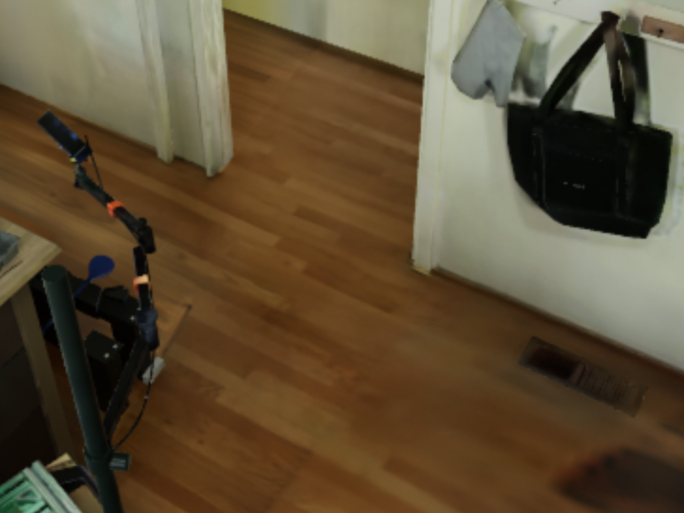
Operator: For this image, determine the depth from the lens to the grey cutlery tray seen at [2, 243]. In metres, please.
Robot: 2.34m
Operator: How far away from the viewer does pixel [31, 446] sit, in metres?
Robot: 2.66m
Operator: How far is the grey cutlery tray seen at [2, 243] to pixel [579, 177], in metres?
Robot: 1.52m
